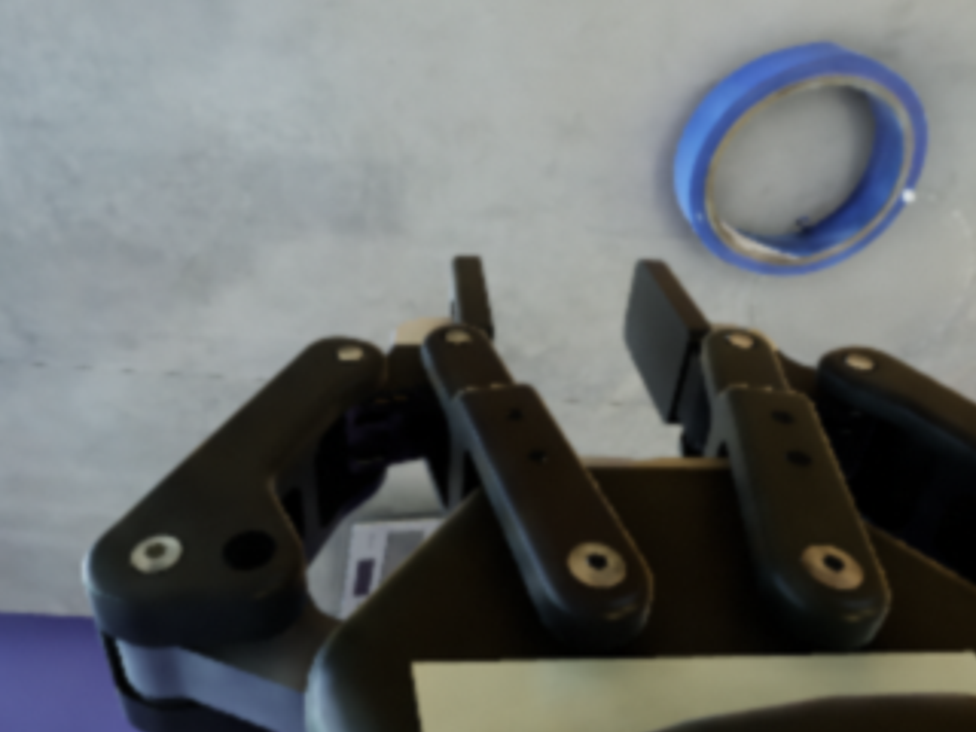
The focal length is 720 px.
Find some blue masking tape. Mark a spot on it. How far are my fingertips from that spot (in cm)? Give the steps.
Where the fingertips would meet: pixel (555, 292), depth ≈ 17.2 cm
Blue masking tape: pixel (806, 71), depth ≈ 27.5 cm
Ahead = object depth - fingertip depth = 27.5 - 17.2 = 10.3 cm
Right of the fingertips ≈ 11.0 cm
Down from the fingertips ≈ -9.2 cm
Distance = sqrt(ahead^2 + right^2 + down^2) = sqrt(10.3^2 + 11.0^2 + (-9.2)^2) = 17.7 cm
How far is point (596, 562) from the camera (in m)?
0.07
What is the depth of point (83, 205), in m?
0.34
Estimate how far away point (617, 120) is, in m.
0.31
